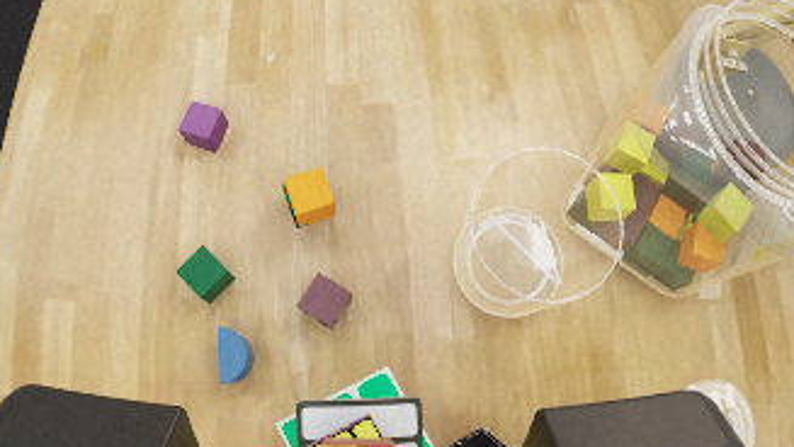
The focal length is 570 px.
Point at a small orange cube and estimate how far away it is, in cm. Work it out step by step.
Position in the image: (307, 190)
Opposite edges: (303, 172), (318, 220)
Apparent size = √((318 - 303)² + (220 - 172)²) = 50 px
Physical size ≈ 3.2 cm
Depth = focal length × physical size / apparent size = 570 × 3.2 / 50 = 36.5 cm
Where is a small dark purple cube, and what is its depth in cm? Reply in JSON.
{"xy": [331, 309], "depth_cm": 34.1}
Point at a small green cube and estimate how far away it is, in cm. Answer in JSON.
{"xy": [212, 270], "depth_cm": 35.0}
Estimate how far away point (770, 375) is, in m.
0.339
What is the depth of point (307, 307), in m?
0.341
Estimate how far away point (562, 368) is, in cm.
34.9
